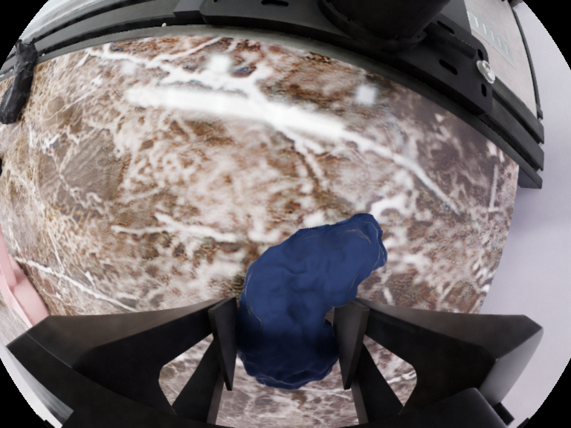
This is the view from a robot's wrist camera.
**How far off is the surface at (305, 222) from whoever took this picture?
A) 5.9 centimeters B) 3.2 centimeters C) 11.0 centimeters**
C

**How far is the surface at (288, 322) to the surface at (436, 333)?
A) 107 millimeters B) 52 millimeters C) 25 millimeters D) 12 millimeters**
B

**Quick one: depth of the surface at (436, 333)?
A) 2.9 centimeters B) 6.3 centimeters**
A

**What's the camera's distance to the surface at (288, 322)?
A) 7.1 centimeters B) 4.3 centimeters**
A

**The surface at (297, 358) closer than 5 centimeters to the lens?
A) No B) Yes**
A

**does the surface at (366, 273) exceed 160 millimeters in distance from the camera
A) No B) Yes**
A

